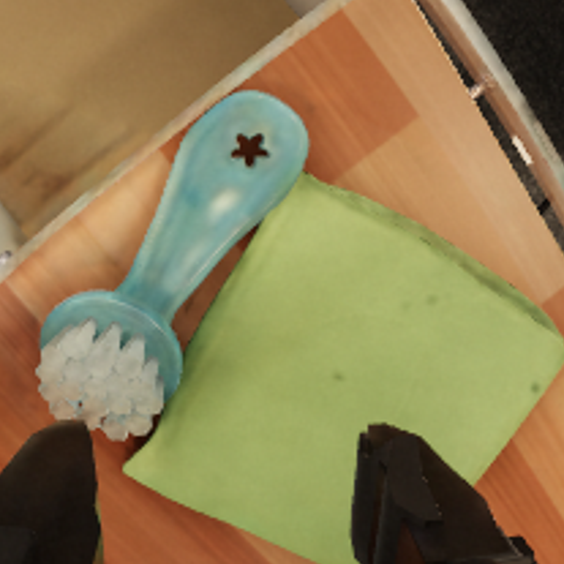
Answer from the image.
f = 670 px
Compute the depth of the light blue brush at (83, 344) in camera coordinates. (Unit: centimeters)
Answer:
15.6 centimeters
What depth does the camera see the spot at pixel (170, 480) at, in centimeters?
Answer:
19.6 centimeters
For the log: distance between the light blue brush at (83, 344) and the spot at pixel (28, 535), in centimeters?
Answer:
7.1 centimeters
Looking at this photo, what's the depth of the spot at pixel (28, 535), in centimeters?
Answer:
9.0 centimeters
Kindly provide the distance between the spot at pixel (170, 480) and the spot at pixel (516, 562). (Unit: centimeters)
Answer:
13.0 centimeters
